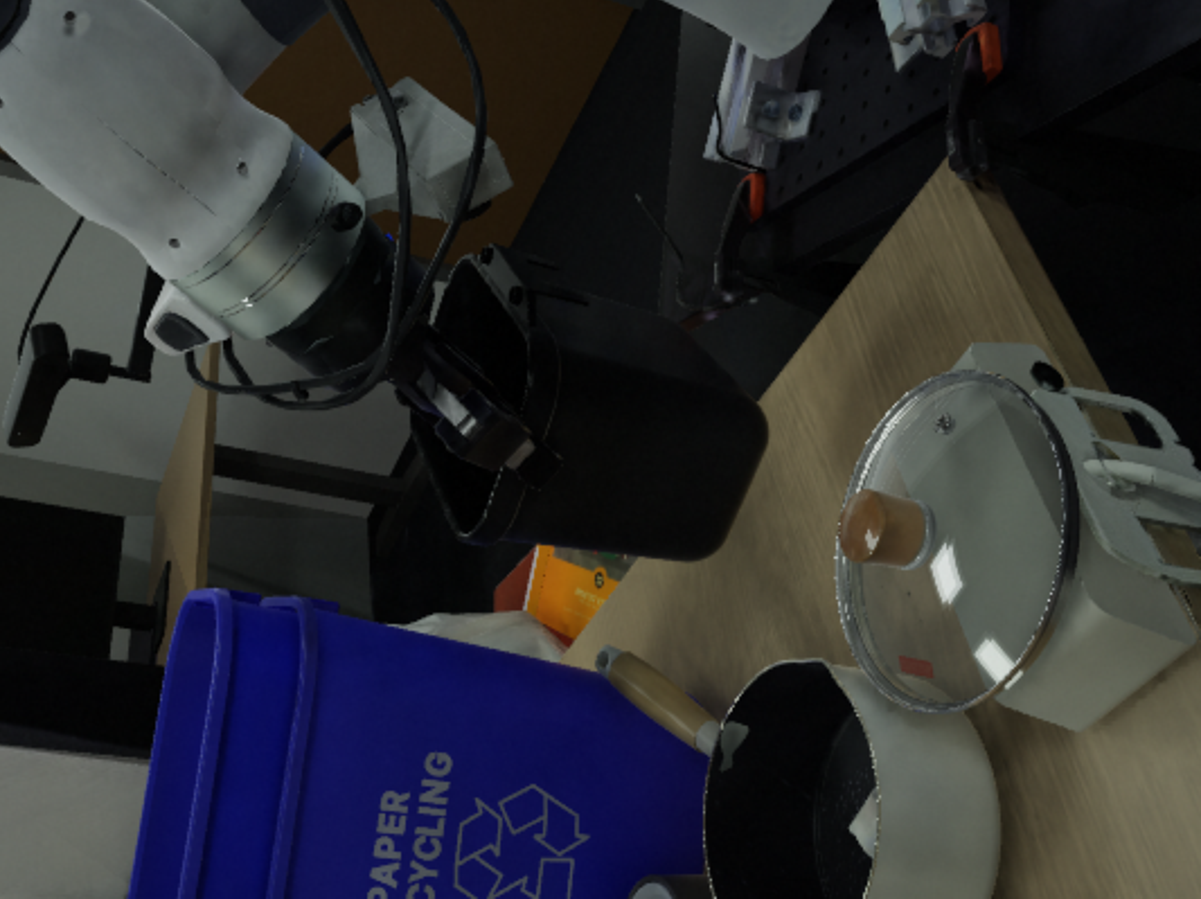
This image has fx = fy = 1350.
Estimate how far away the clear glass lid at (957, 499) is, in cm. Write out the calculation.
Physical size ≈ 16.7 cm
Edges: (957, 370), (957, 711)
Size in pixels = 711 - 370 = 341 px
Depth = focal length * physical size / size in pixels = 1350 * 16.7 / 341 = 66.1 cm
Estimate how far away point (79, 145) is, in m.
0.53
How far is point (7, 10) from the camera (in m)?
0.51
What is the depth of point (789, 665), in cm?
75.1
